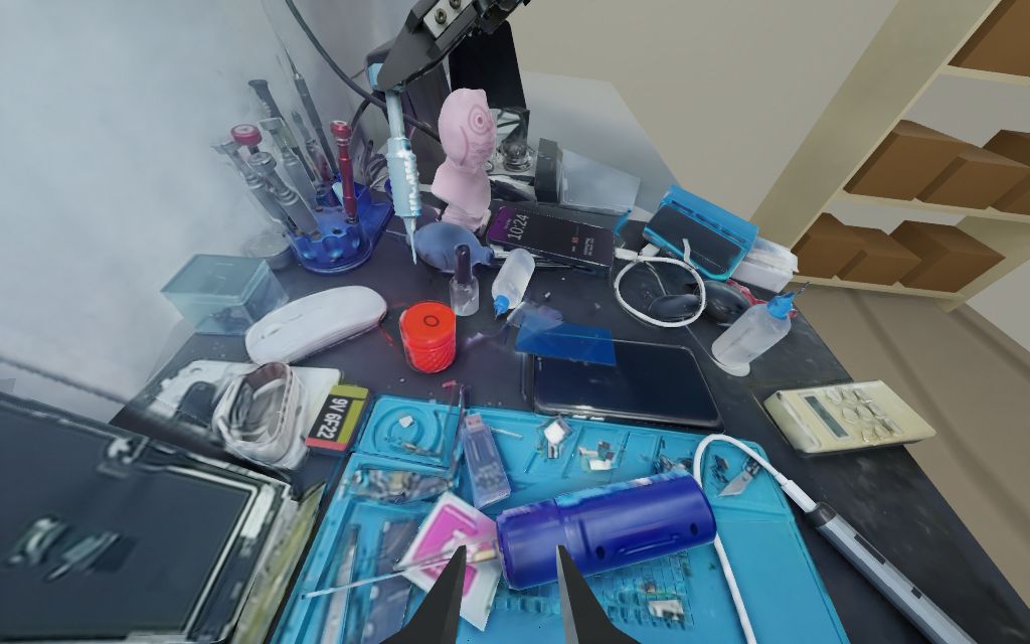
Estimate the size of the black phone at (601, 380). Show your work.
Physical size: about 14.9 cm
Edge pixels: (533, 372), (710, 393)
Size in pixels = sqrt((710 - 533)^2 + (393 - 372)^2) = 178 px
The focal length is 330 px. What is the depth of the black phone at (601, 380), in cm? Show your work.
Depth = focal length * physical size / size in pixels = 330 * 14.9 / 178 = 27.6 cm
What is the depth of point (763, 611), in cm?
18.6
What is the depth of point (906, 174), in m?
1.230
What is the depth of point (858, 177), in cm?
126.1
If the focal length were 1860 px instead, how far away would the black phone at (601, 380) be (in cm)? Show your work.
Depth = focal length * physical size / size in pixels = 1860 * 14.9 / 178 = 155.7 cm
